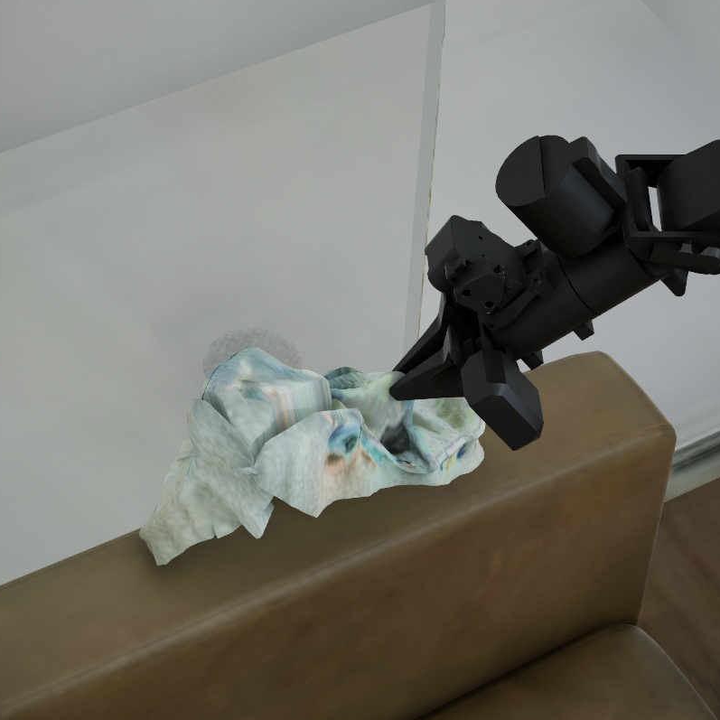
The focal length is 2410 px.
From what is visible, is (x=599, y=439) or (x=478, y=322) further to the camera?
(x=599, y=439)

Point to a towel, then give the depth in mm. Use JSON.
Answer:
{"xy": [274, 452], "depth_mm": 1608}

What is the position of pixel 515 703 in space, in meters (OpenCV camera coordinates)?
(0.124, 0.274, 1.928)

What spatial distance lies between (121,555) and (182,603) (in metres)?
0.06

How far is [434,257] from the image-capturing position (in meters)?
1.59

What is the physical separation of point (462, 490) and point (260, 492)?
0.20 m

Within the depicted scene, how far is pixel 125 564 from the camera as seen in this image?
171.0cm

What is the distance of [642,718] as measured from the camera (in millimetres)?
1910

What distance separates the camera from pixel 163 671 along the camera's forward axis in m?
1.69

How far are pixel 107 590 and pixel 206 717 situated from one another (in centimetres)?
14.0

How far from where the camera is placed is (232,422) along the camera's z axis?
63.72 inches

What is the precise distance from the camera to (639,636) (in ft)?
6.53

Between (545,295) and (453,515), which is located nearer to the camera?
(545,295)

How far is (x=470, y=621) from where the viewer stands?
6.126ft

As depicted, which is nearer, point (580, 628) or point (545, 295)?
point (545, 295)

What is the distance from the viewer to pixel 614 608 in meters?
1.98

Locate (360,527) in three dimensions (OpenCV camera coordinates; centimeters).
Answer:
(0.1, 12.0, 174.0)

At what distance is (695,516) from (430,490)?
3.105 feet
